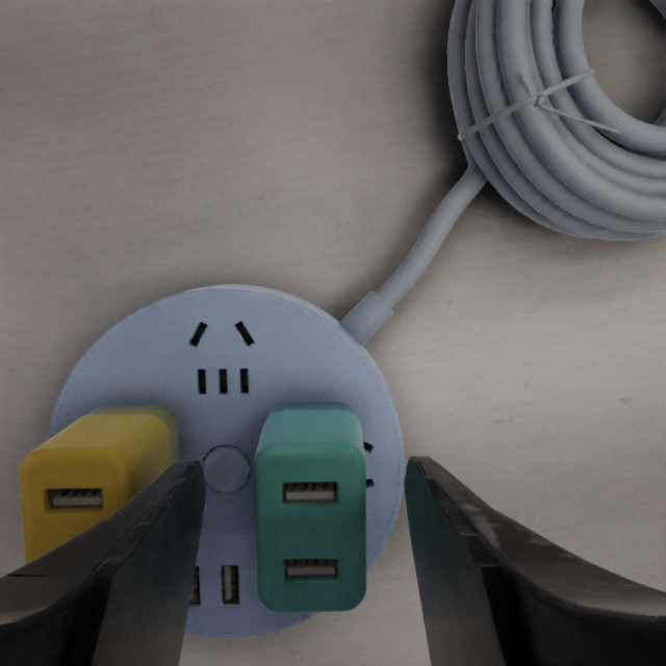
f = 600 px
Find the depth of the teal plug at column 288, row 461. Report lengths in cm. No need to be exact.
14 cm or so.
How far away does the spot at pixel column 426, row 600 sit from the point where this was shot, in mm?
It's roughly 125 mm from the lens.
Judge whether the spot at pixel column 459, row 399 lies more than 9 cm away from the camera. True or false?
True.
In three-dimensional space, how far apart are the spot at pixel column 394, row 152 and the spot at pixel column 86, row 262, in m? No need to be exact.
Roughly 0.11 m in a straight line.
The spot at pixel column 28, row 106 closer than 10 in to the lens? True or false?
True.
